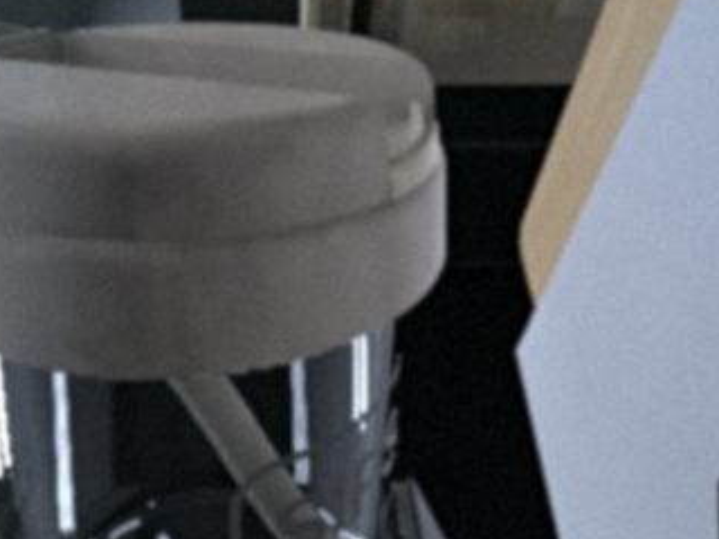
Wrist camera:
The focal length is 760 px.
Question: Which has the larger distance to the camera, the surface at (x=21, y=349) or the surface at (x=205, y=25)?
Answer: the surface at (x=205, y=25)

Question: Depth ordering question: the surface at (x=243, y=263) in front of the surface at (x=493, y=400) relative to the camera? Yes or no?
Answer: yes

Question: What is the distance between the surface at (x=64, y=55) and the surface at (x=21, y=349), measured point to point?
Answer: 6.9 centimeters

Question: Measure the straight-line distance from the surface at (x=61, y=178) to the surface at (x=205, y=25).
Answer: 7.1 centimeters

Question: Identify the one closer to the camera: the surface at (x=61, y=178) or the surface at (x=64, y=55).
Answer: the surface at (x=61, y=178)

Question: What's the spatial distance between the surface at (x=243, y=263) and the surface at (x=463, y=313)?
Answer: 178.3 centimeters

